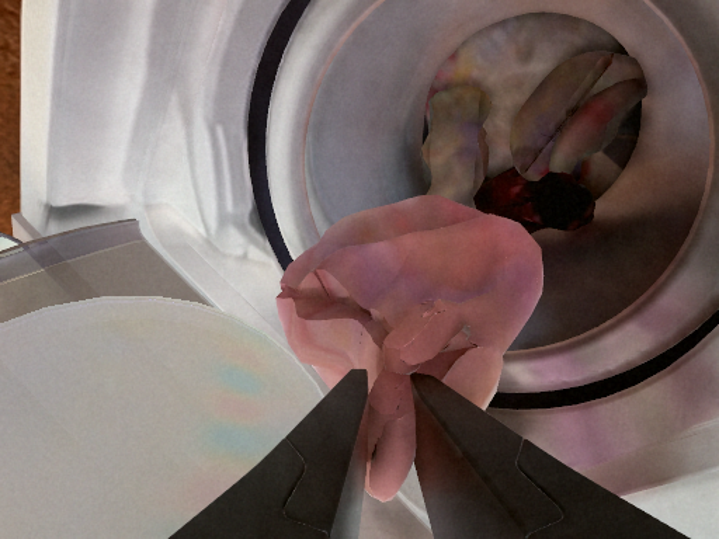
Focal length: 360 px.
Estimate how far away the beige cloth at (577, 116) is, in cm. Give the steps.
Physical size: about 7.8 cm
Edges: (538, 85), (610, 143)
Size in the image = sqrt((610 - 538)^2 + (143 - 85)^2) = 92 px
Distance from the camera = focal length * physical size / size in the image = 360 * 7.8 / 92 = 30.5 cm
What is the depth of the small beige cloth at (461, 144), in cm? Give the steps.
Physical size: about 6.0 cm
Edges: (425, 139), (488, 149)
Size in the image = sqrt((488 - 425)^2 + (149 - 139)^2) = 64 px
Distance from the camera = focal length * physical size / size in the image = 360 * 6.0 / 64 = 33.8 cm
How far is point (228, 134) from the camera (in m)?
0.182
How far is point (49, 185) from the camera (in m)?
0.165
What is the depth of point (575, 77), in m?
0.286
